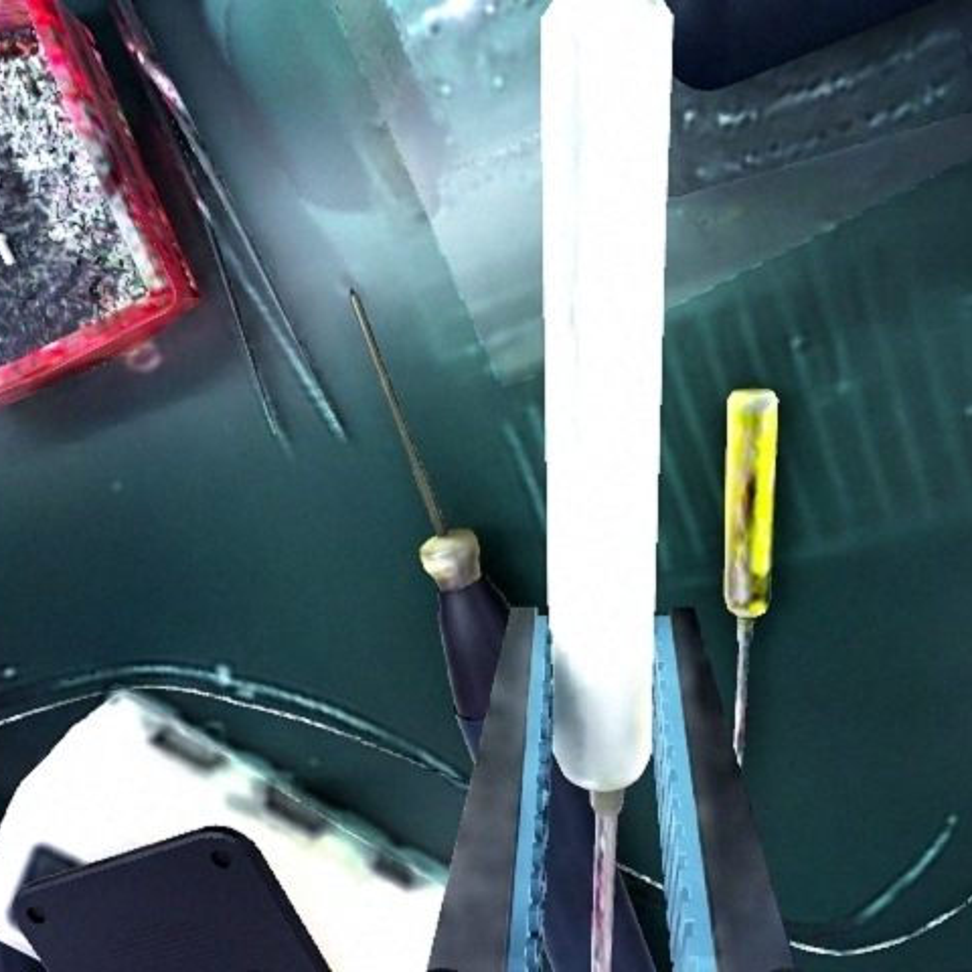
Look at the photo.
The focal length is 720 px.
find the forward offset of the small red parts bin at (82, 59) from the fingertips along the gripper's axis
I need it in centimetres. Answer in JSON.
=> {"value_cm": 14.6}
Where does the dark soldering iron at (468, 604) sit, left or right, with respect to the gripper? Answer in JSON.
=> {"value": "left"}
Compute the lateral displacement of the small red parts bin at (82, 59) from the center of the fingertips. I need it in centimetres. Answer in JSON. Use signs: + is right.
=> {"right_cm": -14.9}
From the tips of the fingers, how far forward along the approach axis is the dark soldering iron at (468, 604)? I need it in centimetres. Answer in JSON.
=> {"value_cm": 7.2}
